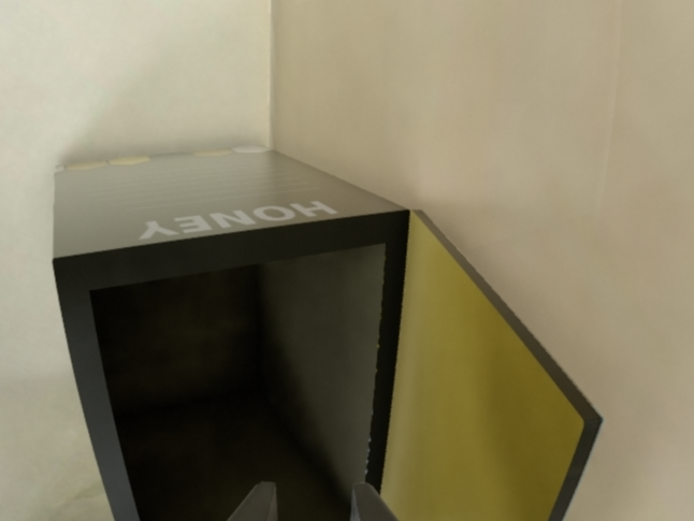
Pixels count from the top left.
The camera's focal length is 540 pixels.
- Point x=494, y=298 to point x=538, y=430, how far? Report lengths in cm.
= 3.0
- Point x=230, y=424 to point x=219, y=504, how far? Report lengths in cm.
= 5.6
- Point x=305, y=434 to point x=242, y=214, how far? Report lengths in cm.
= 13.4
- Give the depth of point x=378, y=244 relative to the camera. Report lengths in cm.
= 16.2
